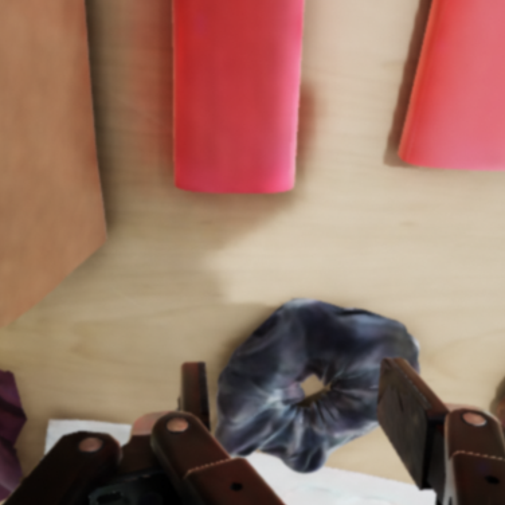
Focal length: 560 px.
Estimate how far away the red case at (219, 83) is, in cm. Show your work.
Real span ≈ 3.8 cm
Edges: (173, 83), (299, 83)
Apparent span = 299 − 173 = 126 px
Distance = focal length × real span / apparent span = 560 × 3.8 / 126 = 16.9 cm
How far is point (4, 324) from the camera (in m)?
0.17
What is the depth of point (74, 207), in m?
0.19
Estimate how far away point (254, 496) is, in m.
0.09
